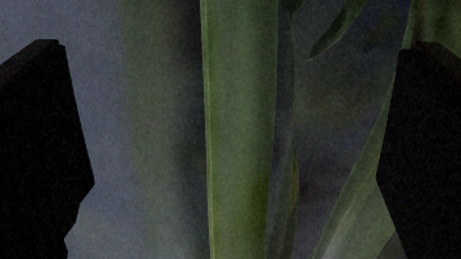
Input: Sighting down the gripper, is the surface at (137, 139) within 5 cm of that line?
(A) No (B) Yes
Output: (A) No
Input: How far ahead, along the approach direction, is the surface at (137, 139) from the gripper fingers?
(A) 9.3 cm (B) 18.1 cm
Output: (A) 9.3 cm
